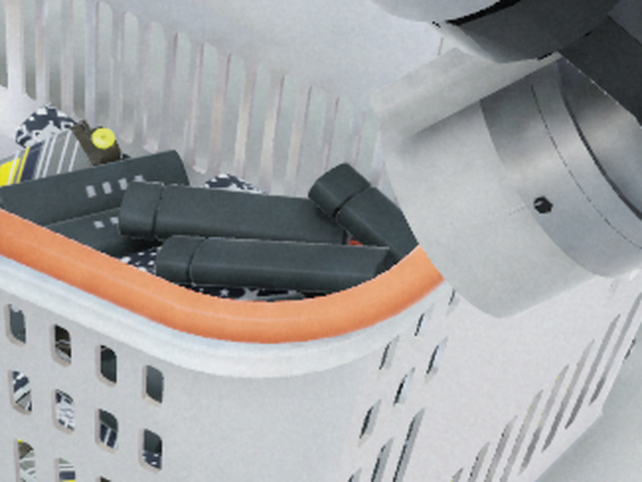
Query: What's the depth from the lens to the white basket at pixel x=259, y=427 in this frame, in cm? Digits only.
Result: 129
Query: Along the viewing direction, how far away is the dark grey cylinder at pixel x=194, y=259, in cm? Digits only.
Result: 160
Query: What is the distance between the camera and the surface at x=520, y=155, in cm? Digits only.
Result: 100
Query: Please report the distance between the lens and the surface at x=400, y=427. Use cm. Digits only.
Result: 136
